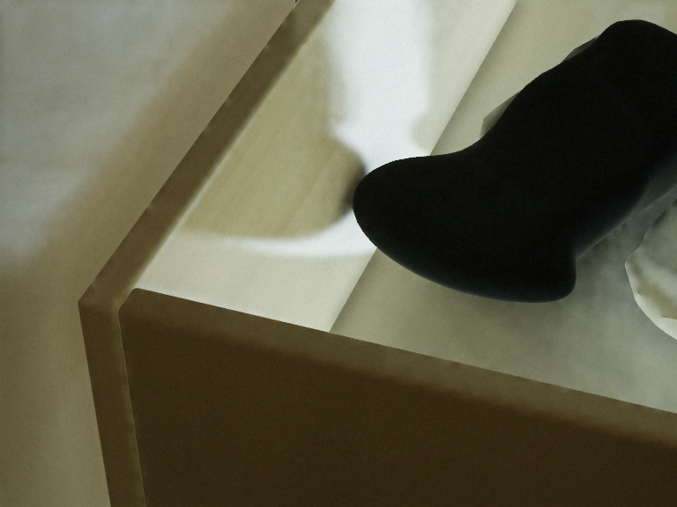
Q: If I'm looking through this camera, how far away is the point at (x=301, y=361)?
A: 50.7 centimetres, roughly.
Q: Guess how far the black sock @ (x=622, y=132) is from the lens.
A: 73.7 centimetres from the camera.
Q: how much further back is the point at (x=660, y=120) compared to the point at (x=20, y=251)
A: I'd say 23.6 centimetres.
